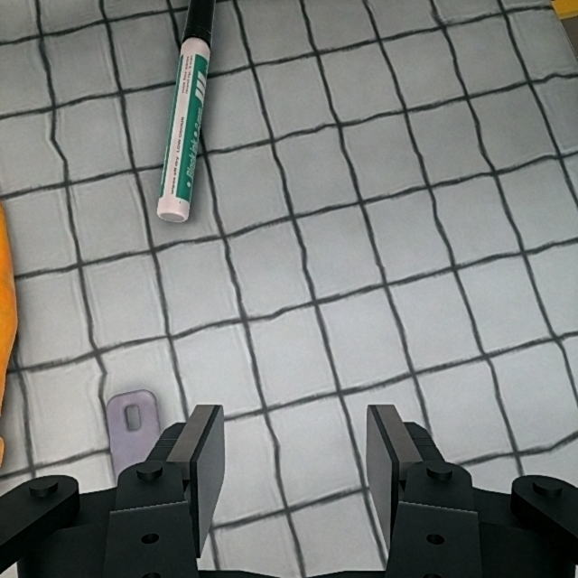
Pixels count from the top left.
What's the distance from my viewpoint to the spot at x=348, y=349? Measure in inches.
Around 11.3 inches
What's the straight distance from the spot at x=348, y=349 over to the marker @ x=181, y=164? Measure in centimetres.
Around 12.9 centimetres
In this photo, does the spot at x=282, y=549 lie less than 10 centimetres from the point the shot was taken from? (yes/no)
No
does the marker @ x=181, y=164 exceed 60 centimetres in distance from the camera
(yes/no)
No
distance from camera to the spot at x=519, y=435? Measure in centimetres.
Around 27.8 centimetres
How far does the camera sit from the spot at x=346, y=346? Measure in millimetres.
Around 287 millimetres
